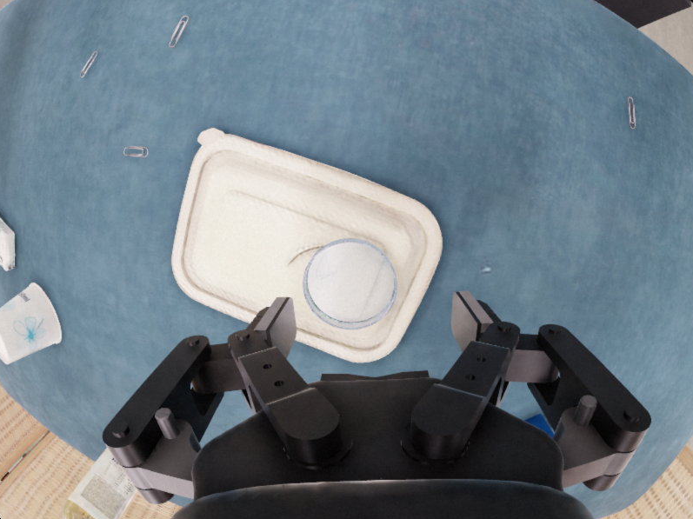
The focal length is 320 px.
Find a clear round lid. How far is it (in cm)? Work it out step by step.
Position in the image: (356, 296)
Edges: (302, 283), (397, 283)
Span in pixels = 397 - 302 = 95 px
Real span ≈ 6.3 cm
Distance from the camera = focal length · real span / span in pixels = 320 · 6.3 / 95 = 21.2 cm
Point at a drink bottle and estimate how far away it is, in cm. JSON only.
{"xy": [109, 481], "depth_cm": 20.2}
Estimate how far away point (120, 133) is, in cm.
18.5
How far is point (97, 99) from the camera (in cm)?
17.6
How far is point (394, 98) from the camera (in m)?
0.187
